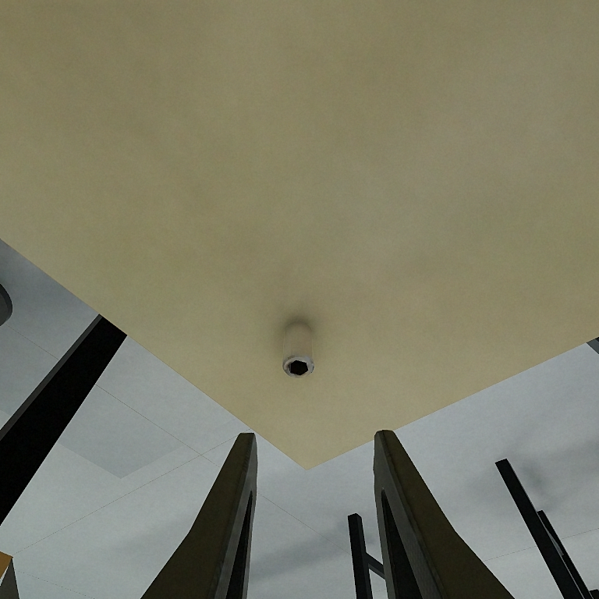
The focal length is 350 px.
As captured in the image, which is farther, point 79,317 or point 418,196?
point 79,317

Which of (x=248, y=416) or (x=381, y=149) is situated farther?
(x=248, y=416)

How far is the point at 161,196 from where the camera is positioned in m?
0.121

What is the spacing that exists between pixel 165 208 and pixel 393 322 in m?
0.100

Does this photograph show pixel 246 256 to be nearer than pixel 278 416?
Yes

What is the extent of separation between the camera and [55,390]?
17.87 inches

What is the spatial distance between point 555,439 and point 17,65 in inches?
69.26

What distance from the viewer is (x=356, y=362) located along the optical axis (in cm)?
16.1

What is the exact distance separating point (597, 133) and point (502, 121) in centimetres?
3.1

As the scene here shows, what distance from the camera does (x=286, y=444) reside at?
193 millimetres

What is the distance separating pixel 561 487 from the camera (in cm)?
152.9

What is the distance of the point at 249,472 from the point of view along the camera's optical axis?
0.092m

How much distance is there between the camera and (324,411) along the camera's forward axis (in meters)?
0.179

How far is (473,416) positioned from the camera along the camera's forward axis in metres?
1.283

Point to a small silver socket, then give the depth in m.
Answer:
(303, 355), 0.130 m

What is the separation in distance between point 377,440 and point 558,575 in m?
1.508

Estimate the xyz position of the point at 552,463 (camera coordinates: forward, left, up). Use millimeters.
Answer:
(1436, -1040, -675)

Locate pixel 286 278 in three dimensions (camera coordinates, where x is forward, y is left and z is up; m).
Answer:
(0.138, 0.005, 0.008)
